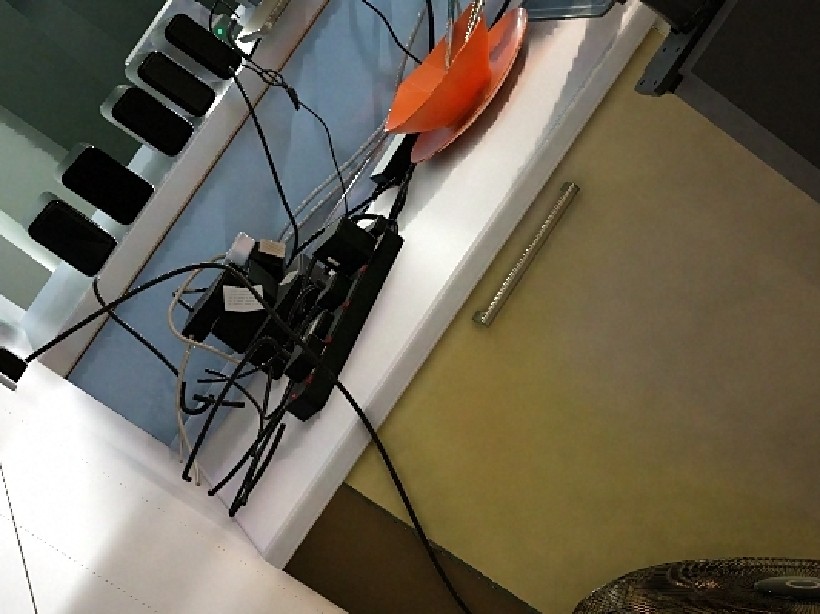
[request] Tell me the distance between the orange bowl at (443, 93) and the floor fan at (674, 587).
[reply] 74 centimeters
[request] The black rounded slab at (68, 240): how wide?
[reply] 6 centimeters
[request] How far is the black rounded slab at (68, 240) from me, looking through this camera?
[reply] 291 centimeters
